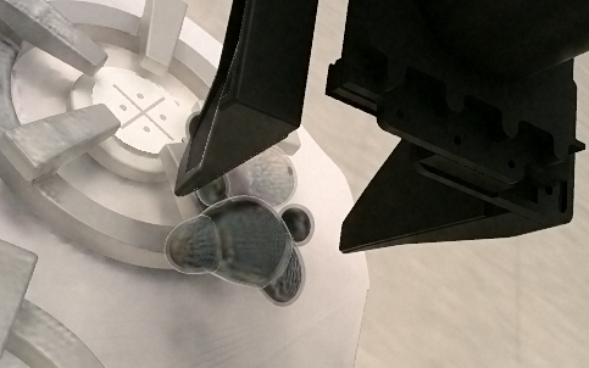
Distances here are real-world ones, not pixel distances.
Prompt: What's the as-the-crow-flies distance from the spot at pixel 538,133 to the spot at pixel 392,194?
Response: 7.2 cm.

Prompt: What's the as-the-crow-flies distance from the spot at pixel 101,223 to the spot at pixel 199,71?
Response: 11.2 cm.

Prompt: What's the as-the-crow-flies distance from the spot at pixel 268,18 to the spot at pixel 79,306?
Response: 12.3 cm.

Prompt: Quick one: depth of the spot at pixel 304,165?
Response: 42.6 cm.

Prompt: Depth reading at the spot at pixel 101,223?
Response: 31.8 cm.

